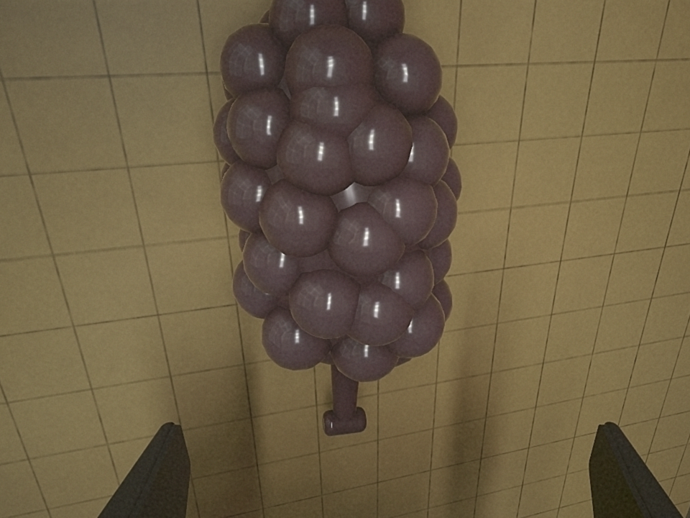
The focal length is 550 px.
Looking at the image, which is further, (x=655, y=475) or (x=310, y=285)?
(x=655, y=475)

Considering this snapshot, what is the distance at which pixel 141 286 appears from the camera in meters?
0.184

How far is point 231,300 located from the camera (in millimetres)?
193

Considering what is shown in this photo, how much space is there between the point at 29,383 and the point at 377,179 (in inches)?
5.51

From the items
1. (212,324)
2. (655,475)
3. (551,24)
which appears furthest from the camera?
(655,475)

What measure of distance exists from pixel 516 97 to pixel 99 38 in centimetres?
12.6

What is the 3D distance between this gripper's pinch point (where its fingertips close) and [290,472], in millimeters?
147

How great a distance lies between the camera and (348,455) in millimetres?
238

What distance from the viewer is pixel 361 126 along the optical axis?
0.405ft

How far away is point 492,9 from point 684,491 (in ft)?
0.990

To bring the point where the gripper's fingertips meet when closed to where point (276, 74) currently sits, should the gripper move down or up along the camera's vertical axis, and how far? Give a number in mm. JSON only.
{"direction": "up", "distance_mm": 77}

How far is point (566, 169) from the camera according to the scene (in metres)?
0.199

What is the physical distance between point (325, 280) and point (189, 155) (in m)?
0.063

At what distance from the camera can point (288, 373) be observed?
0.212 m

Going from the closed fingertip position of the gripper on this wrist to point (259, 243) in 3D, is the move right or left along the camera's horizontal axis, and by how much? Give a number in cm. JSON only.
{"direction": "left", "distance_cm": 3.0}

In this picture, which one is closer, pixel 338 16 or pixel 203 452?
pixel 338 16

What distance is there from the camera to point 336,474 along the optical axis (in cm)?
24.1

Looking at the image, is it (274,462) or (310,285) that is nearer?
(310,285)

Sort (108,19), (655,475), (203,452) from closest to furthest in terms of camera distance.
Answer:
(108,19) < (203,452) < (655,475)

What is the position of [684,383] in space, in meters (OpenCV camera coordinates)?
(0.173, 0.063, 0.270)

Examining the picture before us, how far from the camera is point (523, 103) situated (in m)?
0.184

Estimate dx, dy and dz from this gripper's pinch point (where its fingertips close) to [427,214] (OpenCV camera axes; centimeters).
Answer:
(1.2, -4.5, 3.2)

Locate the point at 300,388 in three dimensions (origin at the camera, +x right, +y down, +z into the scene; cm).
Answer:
(-1.7, 5.0, 21.6)

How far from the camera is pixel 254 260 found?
0.466ft

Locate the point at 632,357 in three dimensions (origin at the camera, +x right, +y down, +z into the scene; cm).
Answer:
(13.5, 4.6, 25.2)

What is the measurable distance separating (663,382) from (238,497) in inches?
8.22

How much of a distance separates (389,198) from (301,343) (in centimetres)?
4.7
